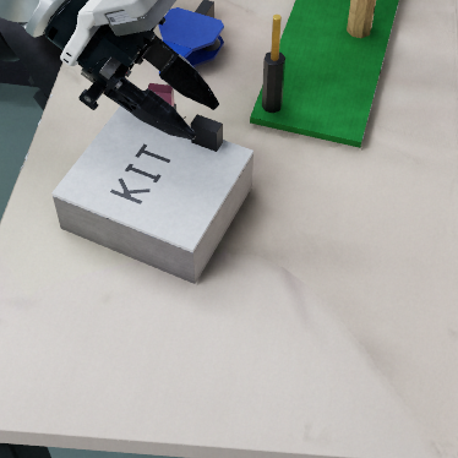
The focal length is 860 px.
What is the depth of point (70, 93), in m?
0.82
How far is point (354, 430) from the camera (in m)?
0.61
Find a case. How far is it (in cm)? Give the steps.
Position in the image: (157, 222)
Endpoints: (83, 152), (235, 214)
Size in pixels = √((235 - 83)² + (214 - 152)²) = 164 px
True size ≈ 13.6 cm
Depth = focal length × true size / size in pixels = 860 × 13.6 / 164 = 71.3 cm
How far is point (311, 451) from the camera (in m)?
0.60
